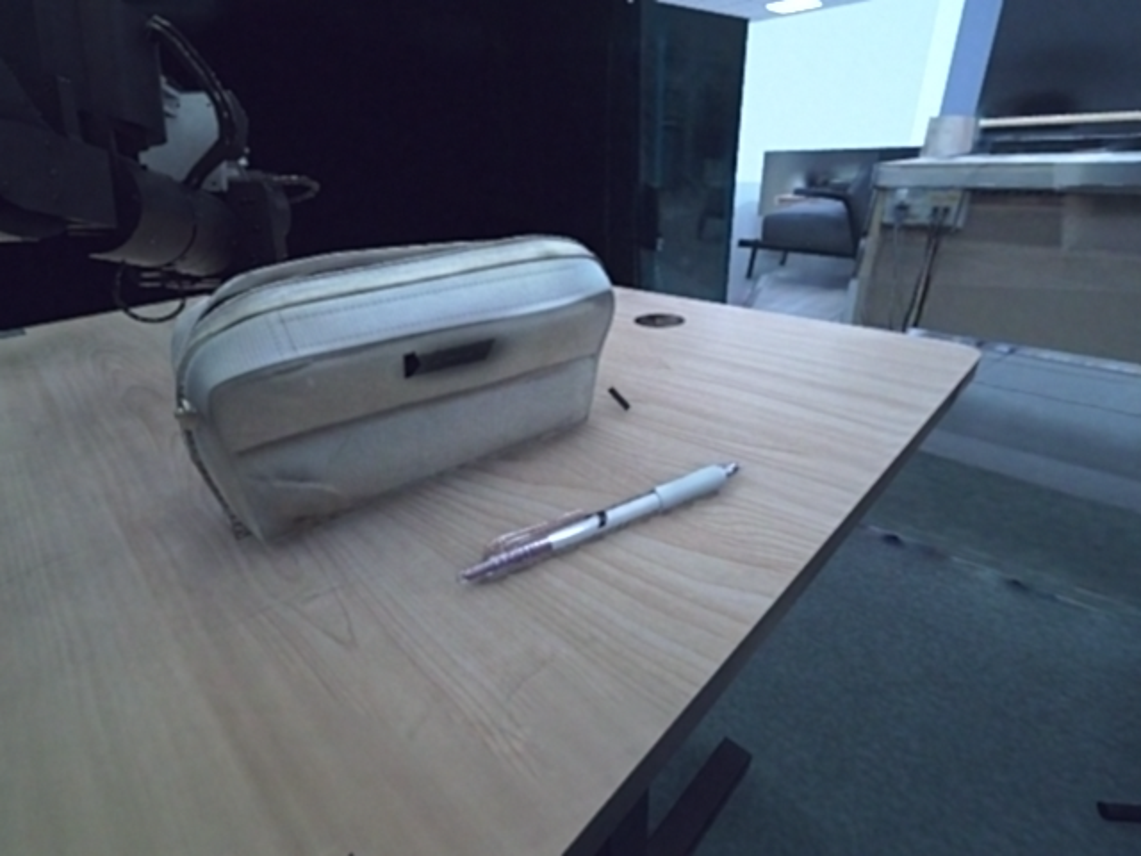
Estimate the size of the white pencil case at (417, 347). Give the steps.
Real span ~ 19.5 cm
Edge pixels: (182, 439), (605, 274)
Apparent span = sqrt((605 - 182)**2 + (439 - 274)**2) = 454 px
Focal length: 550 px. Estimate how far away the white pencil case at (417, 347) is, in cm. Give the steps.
Depth = focal length * real span / apparent span = 550 * 19.5 / 454 = 23.6 cm
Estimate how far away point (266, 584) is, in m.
0.227
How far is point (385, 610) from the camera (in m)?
0.211
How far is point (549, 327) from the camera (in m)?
0.268
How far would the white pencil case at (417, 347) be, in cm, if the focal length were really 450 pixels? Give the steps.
Depth = focal length * real span / apparent span = 450 * 19.5 / 454 = 19.3 cm
